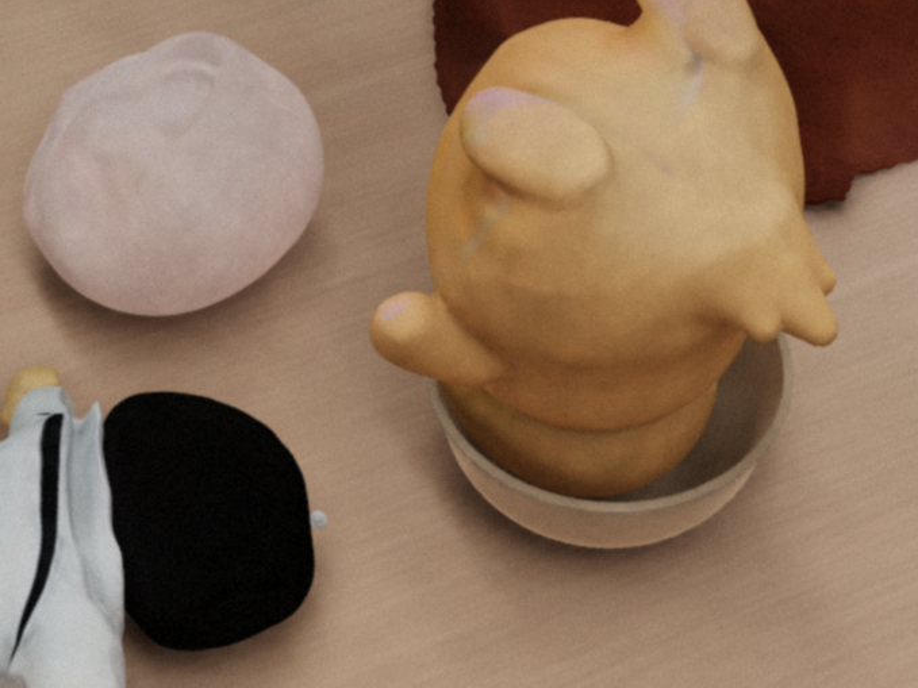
Width-wise, the orange plush toy comes in at 5.0 inches.
In this image, the depth of the orange plush toy is roughly 24.2 inches.
